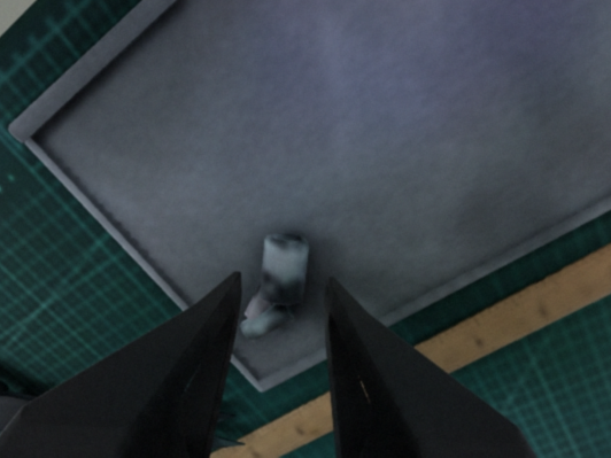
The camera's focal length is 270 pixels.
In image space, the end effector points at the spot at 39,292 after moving down.
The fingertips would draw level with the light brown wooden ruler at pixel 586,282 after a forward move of 1 cm.
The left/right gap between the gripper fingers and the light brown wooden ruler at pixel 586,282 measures 14 cm right.
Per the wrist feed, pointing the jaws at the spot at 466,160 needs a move up.
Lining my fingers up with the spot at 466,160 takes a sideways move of 8 cm right.
